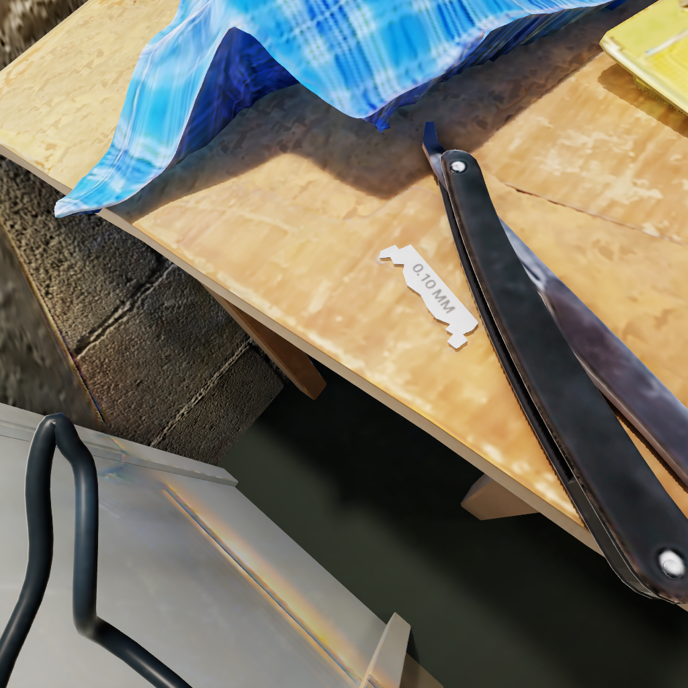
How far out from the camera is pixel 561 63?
172 millimetres

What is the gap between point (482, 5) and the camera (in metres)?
0.14

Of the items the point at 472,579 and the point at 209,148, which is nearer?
the point at 209,148

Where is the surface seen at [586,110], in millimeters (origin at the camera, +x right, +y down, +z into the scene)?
(93, -89, 160)

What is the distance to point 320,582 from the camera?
0.58 metres

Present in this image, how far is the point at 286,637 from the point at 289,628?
0.02 m

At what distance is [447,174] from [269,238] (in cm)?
7.0

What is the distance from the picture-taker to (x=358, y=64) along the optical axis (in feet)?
0.44

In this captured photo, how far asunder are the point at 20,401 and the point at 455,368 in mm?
433

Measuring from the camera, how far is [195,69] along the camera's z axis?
155 millimetres

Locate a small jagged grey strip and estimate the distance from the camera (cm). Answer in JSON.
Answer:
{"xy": [418, 273], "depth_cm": 14.2}

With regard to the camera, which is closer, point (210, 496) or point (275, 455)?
point (210, 496)

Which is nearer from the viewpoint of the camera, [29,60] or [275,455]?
[29,60]

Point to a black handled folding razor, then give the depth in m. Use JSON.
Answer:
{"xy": [566, 361], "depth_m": 0.111}

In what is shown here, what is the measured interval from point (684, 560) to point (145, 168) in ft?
0.70

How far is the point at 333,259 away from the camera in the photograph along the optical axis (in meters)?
0.15

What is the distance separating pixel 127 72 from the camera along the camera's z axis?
0.749 ft

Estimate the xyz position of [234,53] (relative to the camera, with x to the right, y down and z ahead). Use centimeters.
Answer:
(-4.0, -10.7, 15.4)

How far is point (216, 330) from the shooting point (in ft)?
1.82
